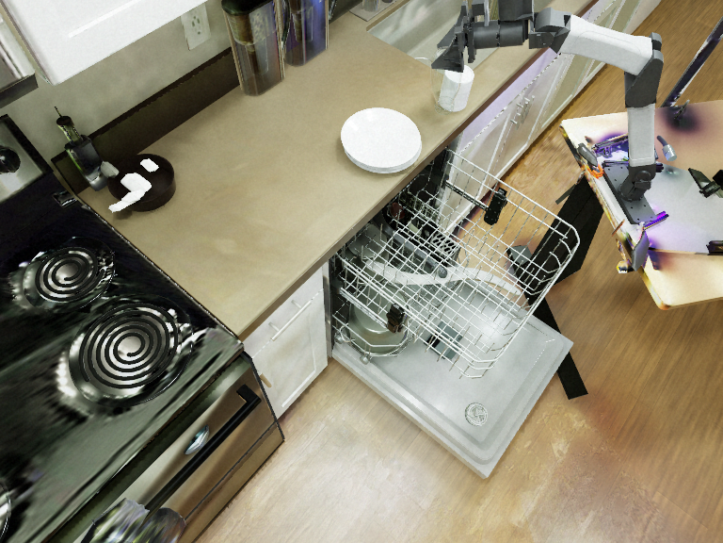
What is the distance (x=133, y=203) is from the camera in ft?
3.79

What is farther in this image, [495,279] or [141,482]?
[495,279]

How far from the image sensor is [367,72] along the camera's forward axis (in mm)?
1480

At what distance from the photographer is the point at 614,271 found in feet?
7.38

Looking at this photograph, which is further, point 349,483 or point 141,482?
point 349,483

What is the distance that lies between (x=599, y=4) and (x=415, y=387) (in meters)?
1.59

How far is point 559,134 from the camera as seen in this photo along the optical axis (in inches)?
104.93

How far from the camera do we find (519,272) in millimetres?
2191

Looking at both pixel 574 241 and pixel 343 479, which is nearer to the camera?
pixel 343 479

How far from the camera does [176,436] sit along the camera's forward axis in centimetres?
101.9

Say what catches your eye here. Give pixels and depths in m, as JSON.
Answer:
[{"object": "cabinet door", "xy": [488, 146], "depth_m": 1.873}, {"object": "dishwasher rack", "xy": [380, 270], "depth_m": 1.549}, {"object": "clear glass container", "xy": [449, 88], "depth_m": 1.234}, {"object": "white plate", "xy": [362, 140], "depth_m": 1.301}, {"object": "water pitcher", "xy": [260, 26], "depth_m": 1.254}]

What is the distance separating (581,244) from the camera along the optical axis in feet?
7.28

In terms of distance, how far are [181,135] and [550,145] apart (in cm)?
196.8

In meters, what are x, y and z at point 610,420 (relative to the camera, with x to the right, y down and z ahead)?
(0.943, 0.565, 1.913)

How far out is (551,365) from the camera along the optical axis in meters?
1.78

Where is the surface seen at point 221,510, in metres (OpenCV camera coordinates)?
(-0.457, 0.780, 1.650)

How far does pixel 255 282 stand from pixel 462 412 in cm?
94.1

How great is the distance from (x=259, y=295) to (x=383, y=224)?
59.0cm
